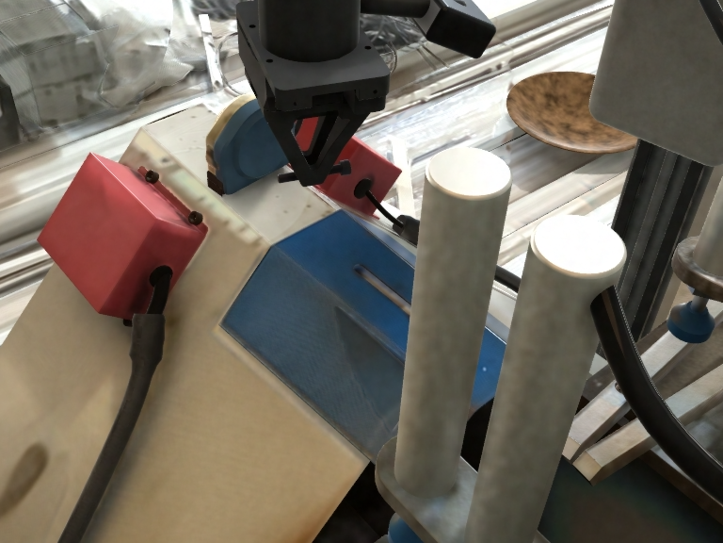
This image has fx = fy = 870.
1. Based on this photo, what's the distance between the hose seen at (682, 447) and pixel (145, 334)?
0.431 m
2. What's the distance from my viewpoint to the hose seen at (682, 447)?
0.231 m
3. How far apart are pixel (315, 73) and pixel (366, 98) in real space, point to point?
0.031 m
4. For this image, determine the depth of pixel (588, 188).
2.279 m
5. Is pixel (666, 15) at less than 2 m from the camera?
yes
6. Given pixel (366, 98) and pixel (145, 334), return the one closer to the camera.
pixel (366, 98)
7. Report the depth value at pixel (315, 73).
0.470 m
